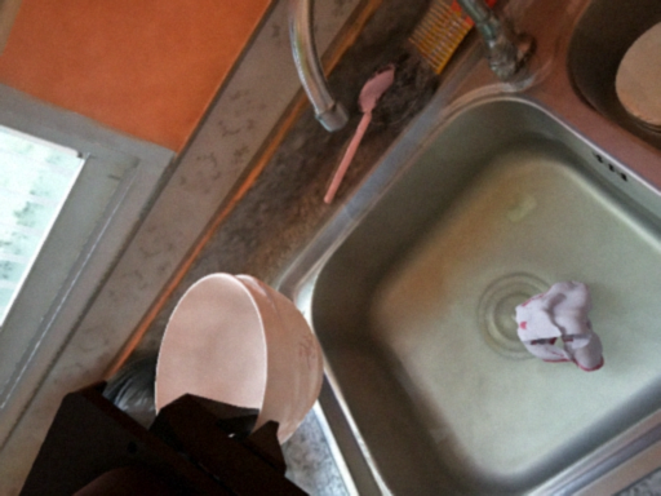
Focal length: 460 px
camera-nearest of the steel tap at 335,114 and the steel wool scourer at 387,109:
steel tap
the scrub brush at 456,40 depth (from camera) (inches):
21
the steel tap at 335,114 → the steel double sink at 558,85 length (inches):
11
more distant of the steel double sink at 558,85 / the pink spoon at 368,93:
pink spoon
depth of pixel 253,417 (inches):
9
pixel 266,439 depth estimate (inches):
8
